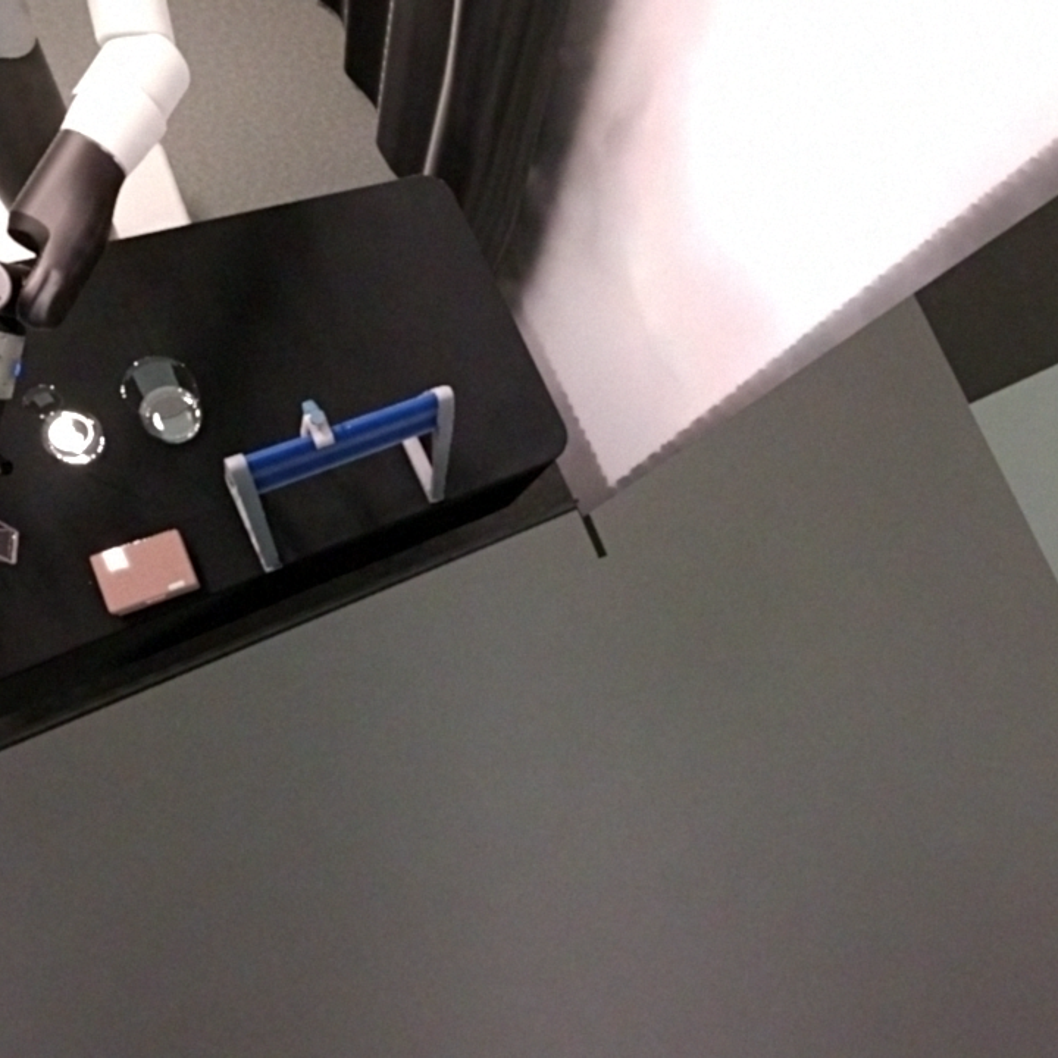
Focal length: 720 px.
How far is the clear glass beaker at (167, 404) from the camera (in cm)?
104.9
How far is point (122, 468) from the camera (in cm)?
108.7
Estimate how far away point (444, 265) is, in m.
1.326
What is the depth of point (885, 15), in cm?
86.8
